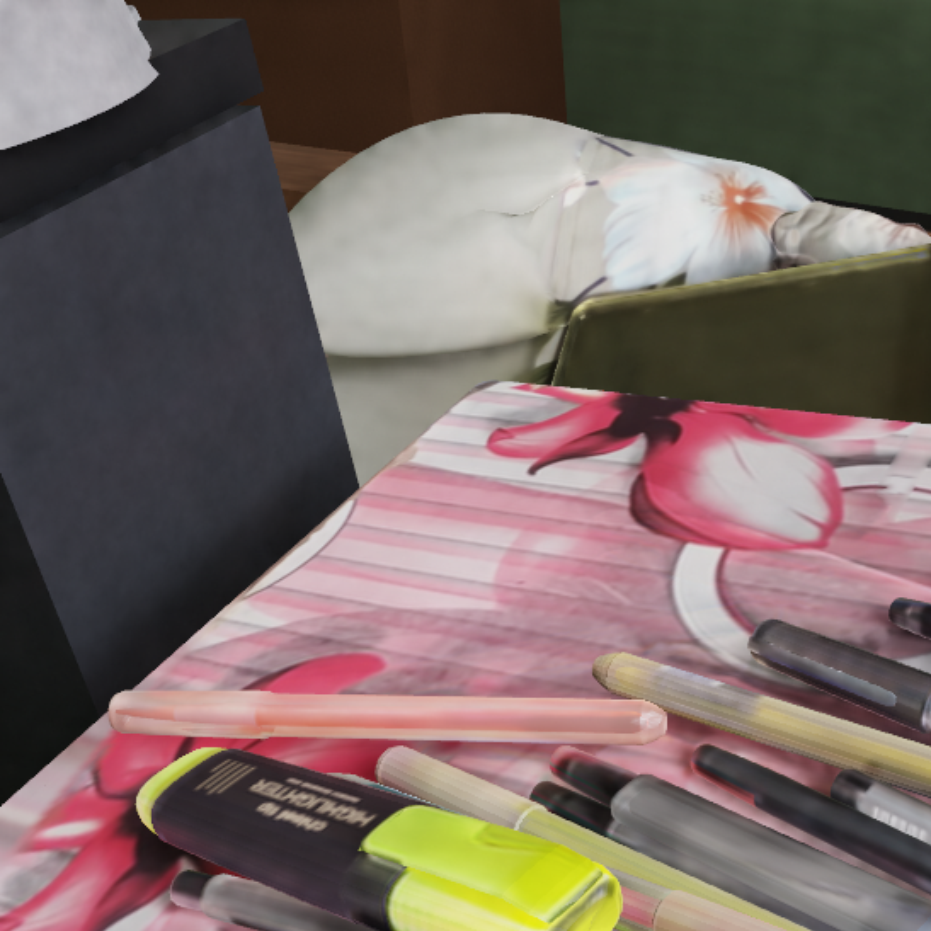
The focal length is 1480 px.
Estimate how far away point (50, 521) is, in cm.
42.2
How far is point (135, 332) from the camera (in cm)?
44.3
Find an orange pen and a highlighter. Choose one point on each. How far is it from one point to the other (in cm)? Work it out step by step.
Orange pen: pixel (385, 720), depth ≈ 34.3 cm
Highlighter: pixel (297, 821), depth ≈ 29.7 cm
Offset across the image ≈ 1.6 cm
Depth offset = 34.3 - 29.7 = 4.6 cm
Straight-line distance = √(offset across the image² + depth offset²) = √(1.6² + 4.6²) = 4.9 cm
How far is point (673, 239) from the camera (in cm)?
91.3
